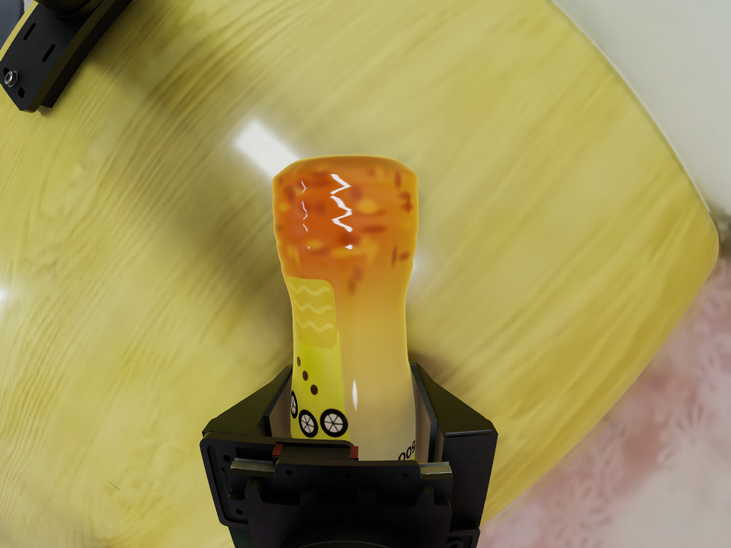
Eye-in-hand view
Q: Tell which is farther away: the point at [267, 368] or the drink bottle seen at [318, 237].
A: The point at [267, 368].
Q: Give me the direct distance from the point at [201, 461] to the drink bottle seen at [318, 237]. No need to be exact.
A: Roughly 21 cm.
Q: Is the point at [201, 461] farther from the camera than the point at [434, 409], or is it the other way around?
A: The point at [201, 461].
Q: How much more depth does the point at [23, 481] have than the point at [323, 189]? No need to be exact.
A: Roughly 11 cm.
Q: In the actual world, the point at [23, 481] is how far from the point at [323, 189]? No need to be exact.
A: Roughly 46 cm.
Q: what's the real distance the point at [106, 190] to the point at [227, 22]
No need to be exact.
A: Roughly 14 cm.
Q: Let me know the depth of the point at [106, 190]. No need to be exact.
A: Roughly 21 cm.
